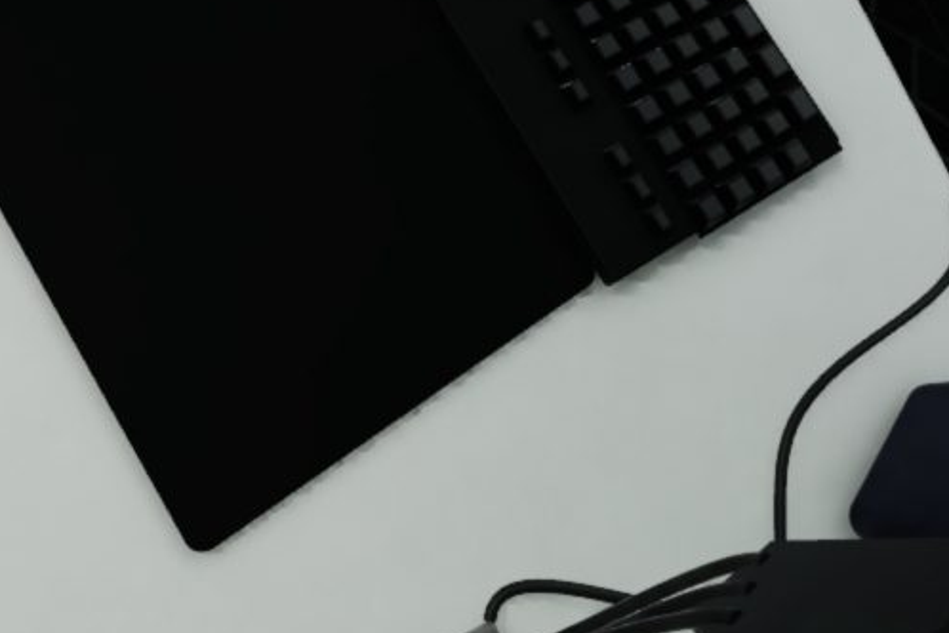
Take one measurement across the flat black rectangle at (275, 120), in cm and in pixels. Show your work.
True size ≈ 21.9 cm
Edge pixels: (27, 259), (443, 27)
Size in the image = √((443 - 27)² + (259 - 27)²) = 476 px
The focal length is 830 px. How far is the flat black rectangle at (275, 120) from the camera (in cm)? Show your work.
Distance from the camera = focal length × true size / size in the image = 830 × 21.9 / 476 = 38.2 cm
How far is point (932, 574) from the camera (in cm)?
22.3
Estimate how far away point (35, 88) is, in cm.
37.8
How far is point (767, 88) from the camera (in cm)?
44.7
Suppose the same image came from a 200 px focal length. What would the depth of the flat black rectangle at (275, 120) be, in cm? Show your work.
Distance from the camera = focal length × true size / size in the image = 200 × 21.9 / 476 = 9.2 cm
